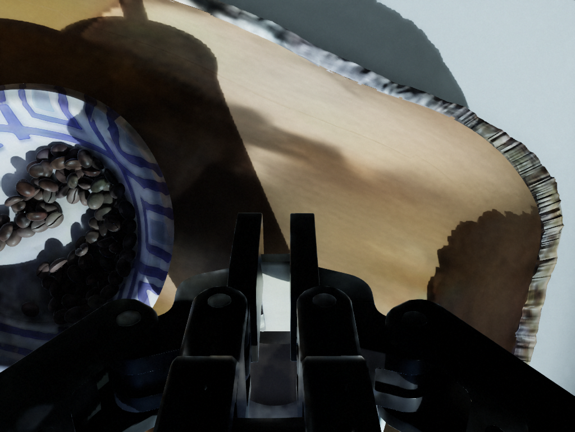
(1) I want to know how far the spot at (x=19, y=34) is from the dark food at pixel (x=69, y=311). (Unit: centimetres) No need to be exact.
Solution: 16 cm
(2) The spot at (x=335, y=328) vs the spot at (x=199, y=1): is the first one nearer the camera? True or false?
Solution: true
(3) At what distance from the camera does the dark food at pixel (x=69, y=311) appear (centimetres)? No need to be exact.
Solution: 34 cm
